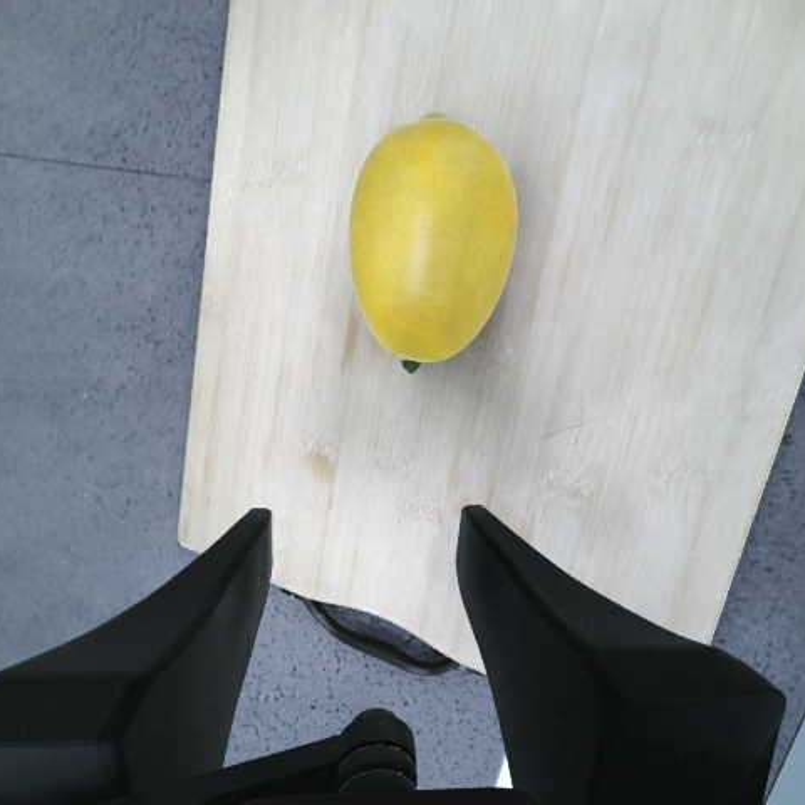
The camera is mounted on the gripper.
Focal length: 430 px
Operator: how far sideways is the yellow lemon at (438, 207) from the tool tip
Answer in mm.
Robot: 24 mm to the right.
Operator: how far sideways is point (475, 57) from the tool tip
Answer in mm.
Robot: 49 mm to the right.
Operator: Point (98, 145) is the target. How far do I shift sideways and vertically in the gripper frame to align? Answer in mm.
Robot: Move 169 mm to the left and 145 mm up.
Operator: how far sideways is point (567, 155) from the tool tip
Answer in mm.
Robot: 83 mm to the right.
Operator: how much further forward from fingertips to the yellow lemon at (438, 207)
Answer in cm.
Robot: 3.7 cm ahead.
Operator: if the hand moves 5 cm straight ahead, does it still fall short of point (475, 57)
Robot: Yes
